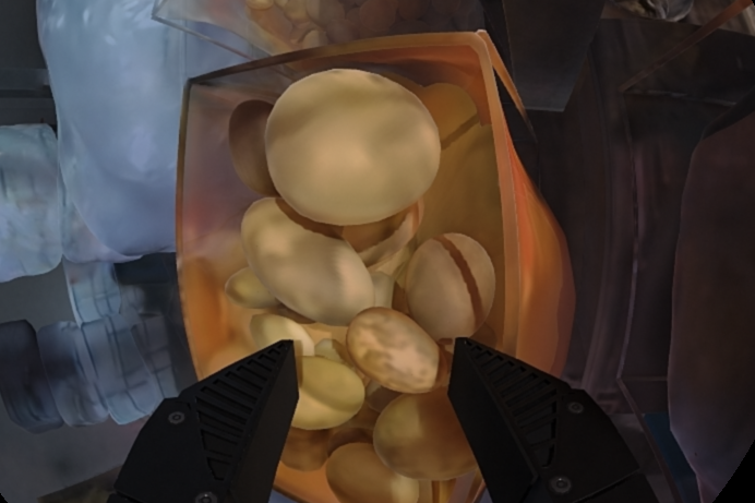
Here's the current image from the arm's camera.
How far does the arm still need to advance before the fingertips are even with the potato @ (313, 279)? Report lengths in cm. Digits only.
2.3

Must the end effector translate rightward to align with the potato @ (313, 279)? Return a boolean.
False

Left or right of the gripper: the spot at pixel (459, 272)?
right

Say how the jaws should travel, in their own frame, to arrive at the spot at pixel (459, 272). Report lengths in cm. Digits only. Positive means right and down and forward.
[3.9, -3.0, 2.5]

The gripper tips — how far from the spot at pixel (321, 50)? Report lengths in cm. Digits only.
13.3

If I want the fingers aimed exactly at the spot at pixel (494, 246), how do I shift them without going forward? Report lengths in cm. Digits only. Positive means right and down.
[7.7, -3.2]

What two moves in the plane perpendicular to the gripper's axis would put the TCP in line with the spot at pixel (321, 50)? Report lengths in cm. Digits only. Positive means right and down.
[-2.3, -12.8]

